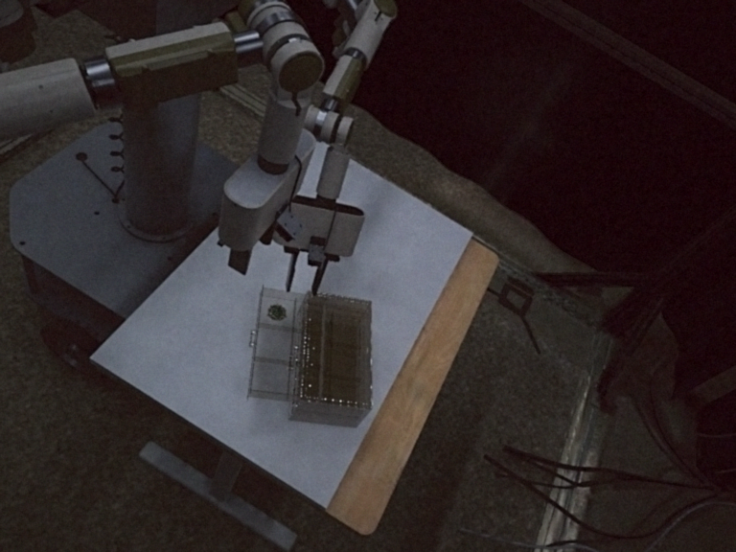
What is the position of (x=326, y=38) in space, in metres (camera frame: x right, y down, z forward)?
(-0.172, -0.978, 2.473)

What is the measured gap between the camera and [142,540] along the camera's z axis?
1453 mm

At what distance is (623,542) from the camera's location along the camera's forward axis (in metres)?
1.84

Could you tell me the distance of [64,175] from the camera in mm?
1531

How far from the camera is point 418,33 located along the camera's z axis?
2248mm

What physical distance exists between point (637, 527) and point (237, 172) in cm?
181.5

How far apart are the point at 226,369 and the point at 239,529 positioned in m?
0.61

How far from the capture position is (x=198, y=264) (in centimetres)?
125.0

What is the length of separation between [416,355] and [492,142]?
53.38 inches

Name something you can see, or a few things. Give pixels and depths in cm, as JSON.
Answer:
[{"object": "clear brown box", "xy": [330, 338], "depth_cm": 113.0}]

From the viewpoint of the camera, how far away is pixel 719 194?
6.784ft

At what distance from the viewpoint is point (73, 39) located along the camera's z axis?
2318 millimetres

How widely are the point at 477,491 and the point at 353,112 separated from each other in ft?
5.29

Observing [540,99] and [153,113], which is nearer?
[153,113]

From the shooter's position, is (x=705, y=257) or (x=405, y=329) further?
(x=705, y=257)

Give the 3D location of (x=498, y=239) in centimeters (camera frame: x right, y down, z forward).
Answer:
(52.9, -14.9, 242.5)

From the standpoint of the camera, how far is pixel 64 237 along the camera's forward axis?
4.708 ft

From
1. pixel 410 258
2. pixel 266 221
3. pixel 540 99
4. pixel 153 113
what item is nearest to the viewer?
pixel 266 221
